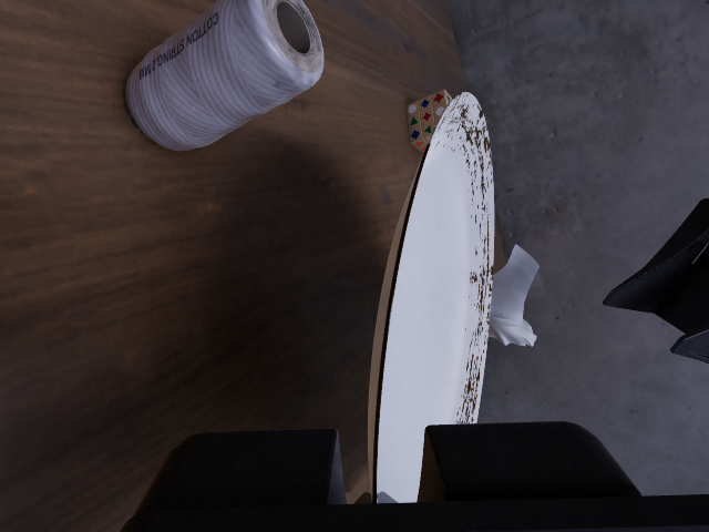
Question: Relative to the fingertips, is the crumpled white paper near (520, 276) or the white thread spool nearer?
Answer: the white thread spool

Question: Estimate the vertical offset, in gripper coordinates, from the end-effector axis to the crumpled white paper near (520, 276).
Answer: down 3.0 cm

